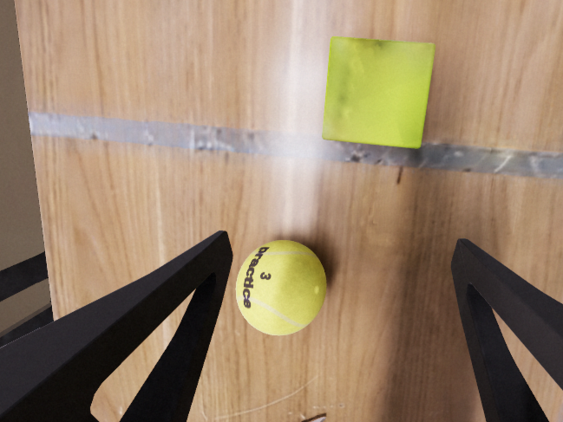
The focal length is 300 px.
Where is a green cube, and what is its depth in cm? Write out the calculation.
Pixel: (372, 86)
Edge pixels: (373, 144), (383, 39)
Apparent span = √((383 - 373)² + (144 - 39)²) = 105 px
True span ≈ 5.6 cm
Depth = focal length · true span / apparent span = 300 · 5.6 / 105 = 16.0 cm
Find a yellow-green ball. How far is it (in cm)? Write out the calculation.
Pixel: (292, 273)
Edge pixels: (281, 240), (281, 335)
Apparent span = 335 - 240 = 95 px
True span ≈ 6.1 cm
Depth = focal length · true span / apparent span = 300 · 6.1 / 95 = 19.3 cm
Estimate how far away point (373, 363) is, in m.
0.260
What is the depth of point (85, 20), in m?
0.230
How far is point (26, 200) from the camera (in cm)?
126.6
